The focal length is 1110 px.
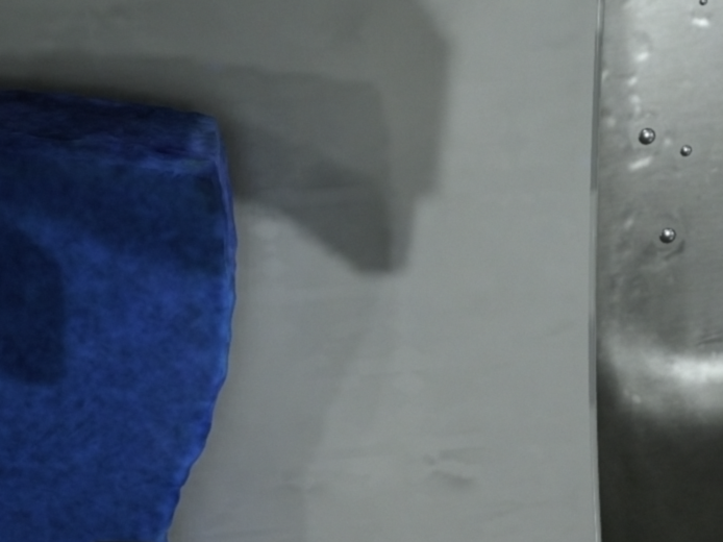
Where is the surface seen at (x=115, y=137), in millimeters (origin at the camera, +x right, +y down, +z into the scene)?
(-37, -20, 168)

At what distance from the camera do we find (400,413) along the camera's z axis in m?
0.209

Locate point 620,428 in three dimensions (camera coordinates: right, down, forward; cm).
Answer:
(11.1, 6.7, 47.0)

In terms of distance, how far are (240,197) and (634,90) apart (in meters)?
0.273

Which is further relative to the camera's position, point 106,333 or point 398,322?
point 398,322

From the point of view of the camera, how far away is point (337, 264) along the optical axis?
0.641 ft

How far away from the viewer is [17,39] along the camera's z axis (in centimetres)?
17.8

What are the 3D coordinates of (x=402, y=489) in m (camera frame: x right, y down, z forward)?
(0.008, 0.042, 0.217)

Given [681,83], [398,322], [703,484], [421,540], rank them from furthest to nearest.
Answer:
1. [703,484]
2. [681,83]
3. [421,540]
4. [398,322]

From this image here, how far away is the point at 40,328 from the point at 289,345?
48 mm

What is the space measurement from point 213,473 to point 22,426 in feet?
0.154

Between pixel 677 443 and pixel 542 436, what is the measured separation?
28.5 cm

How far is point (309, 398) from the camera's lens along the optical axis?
20.7cm

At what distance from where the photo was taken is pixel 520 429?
211mm

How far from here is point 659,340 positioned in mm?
473

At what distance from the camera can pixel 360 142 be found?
18.5cm

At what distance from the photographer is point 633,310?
1.531ft

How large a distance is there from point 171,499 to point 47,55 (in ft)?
0.244

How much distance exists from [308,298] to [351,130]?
3.2cm

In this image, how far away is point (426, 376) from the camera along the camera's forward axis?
20.5 centimetres

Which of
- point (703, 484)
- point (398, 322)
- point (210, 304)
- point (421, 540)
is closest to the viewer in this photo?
point (210, 304)

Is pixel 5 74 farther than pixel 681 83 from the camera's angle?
No

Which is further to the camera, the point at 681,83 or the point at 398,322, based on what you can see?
the point at 681,83
